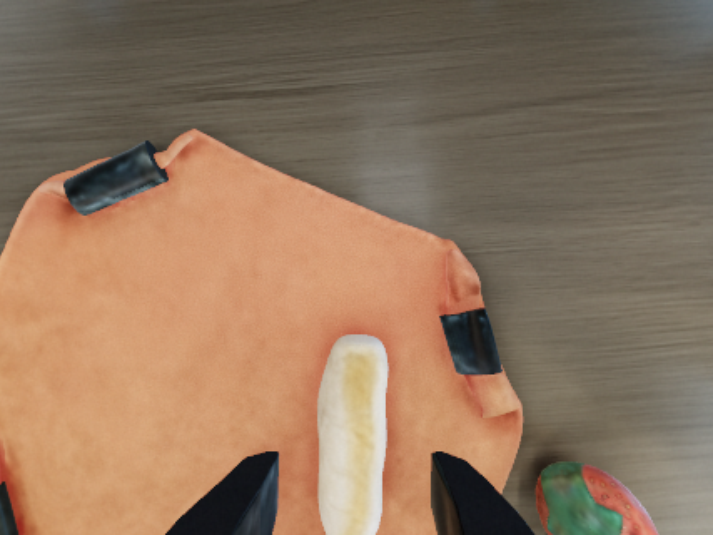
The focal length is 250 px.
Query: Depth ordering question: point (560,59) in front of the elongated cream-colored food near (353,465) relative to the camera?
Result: no
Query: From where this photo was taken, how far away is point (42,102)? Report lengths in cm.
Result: 15.1 centimetres or so.
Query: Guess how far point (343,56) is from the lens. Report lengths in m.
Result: It's 0.149 metres away.
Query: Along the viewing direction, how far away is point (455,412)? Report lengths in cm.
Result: Around 13.4 centimetres.
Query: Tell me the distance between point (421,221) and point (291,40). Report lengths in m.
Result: Estimated: 0.132 metres.
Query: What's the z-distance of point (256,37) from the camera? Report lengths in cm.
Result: 15.1 centimetres.
